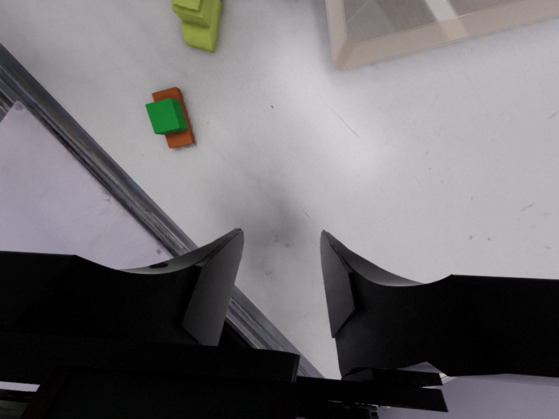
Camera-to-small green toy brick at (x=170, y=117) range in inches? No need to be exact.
9 inches

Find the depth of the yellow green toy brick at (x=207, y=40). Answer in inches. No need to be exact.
9 inches

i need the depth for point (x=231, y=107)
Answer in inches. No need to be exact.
10 inches

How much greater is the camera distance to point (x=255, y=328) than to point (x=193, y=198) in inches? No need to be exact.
3 inches

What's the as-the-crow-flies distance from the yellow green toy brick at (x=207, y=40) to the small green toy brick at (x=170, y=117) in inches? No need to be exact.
4 inches

